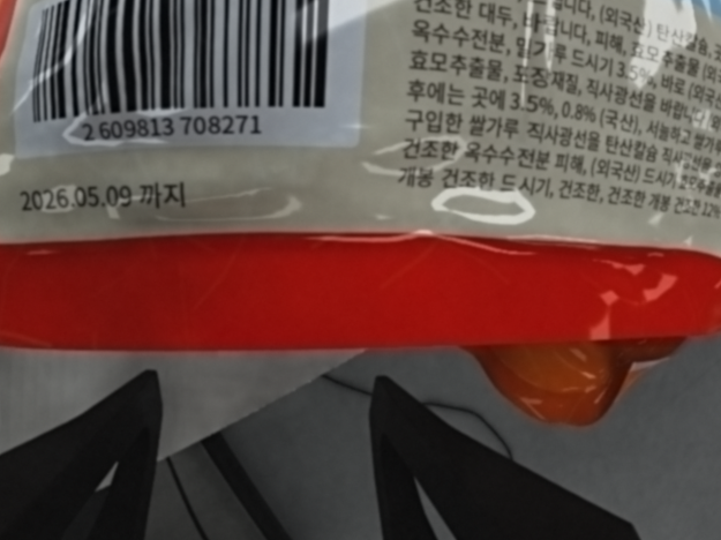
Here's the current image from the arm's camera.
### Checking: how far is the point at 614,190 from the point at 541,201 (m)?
0.014

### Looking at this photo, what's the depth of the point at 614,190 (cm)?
6.9

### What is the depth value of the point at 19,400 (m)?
0.127

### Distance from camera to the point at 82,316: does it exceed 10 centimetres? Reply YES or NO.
NO.

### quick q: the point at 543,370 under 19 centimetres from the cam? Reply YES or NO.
YES.

